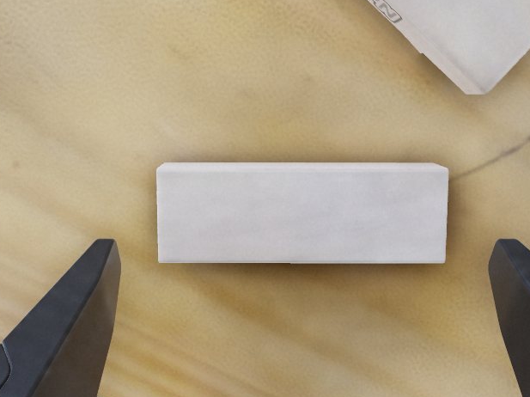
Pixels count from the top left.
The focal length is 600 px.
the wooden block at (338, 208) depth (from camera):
15.5 cm
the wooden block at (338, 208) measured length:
7.5 cm
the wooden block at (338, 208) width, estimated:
2.6 cm
